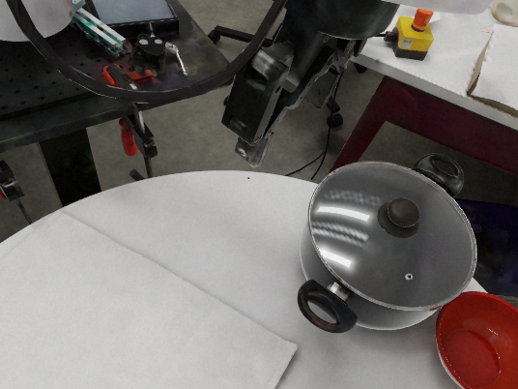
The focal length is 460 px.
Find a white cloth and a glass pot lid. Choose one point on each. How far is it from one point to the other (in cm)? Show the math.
White cloth: at (116, 363), depth ≈ 57.8 cm
Glass pot lid: at (373, 208), depth ≈ 63.5 cm
Difference in the image plane ≈ 38.8 cm
Depth difference = 63.5 − 57.8 = 5.7 cm
Distance = √(difference in the image plane² + depth difference²) = √(38.8² + 5.7²) = 39.2 cm
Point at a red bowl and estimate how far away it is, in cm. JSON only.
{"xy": [516, 374], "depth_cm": 65.5}
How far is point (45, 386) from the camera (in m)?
0.548
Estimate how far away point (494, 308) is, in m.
0.685
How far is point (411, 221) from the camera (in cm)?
60.0
